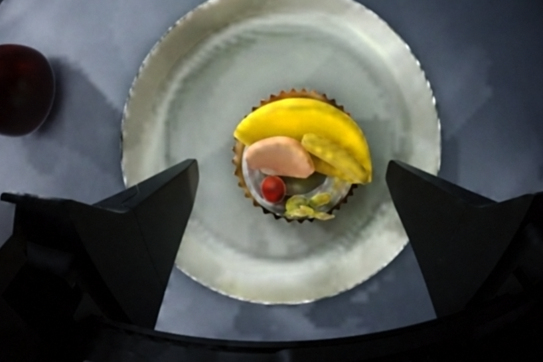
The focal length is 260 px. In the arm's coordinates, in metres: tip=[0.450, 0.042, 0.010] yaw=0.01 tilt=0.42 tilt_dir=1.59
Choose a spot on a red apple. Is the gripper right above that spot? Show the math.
Red apple: at (9, 105)
Spot straight below the gripper: (295, 170)
Offset right in the image ≈ -0.187 m
Offset up in the image ≈ 0.038 m
Image right, in the arm's axes = (cos(yaw), sin(yaw)) = (cos(0.01), sin(0.01)) = (1.000, 0.010)
Image up, in the arm's axes = (-sin(yaw), cos(yaw)) = (-0.010, 1.000)
Move = offset right × image right + offset up × image up = -0.187 × (1.000, 0.010) + 0.038 × (-0.010, 1.000) = (-0.187, 0.036) m
Target = tip + move = (0.450, 0.042) + (-0.187, 0.036) = (0.263, 0.078) m
Length of the move = √((-0.187)² + 0.036²) = 0.190 m
Lined up (within 0.02 m)? 0.190 ≥ 0.02, so no
